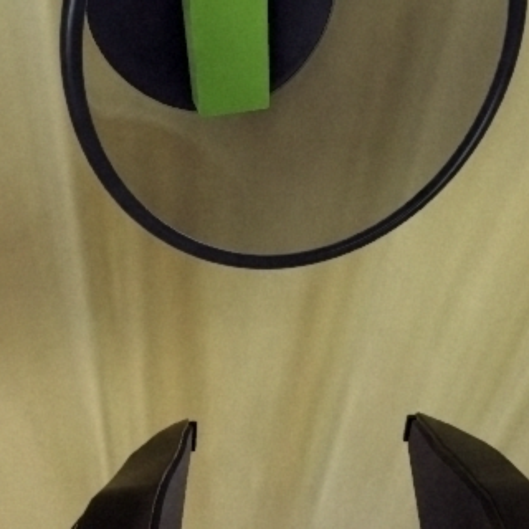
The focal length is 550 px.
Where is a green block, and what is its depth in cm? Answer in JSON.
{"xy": [215, 42], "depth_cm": 16.5}
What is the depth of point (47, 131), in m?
0.183
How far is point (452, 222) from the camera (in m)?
0.262
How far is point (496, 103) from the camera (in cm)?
11.4
